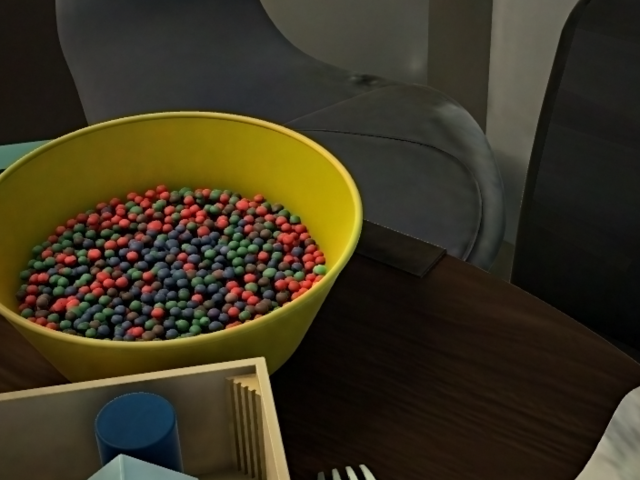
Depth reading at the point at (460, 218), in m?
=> 1.76 metres.
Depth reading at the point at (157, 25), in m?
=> 2.00 metres.
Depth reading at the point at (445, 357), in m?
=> 0.56 metres.
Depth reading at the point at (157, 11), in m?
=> 2.01 metres.
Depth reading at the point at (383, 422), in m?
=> 0.53 metres.
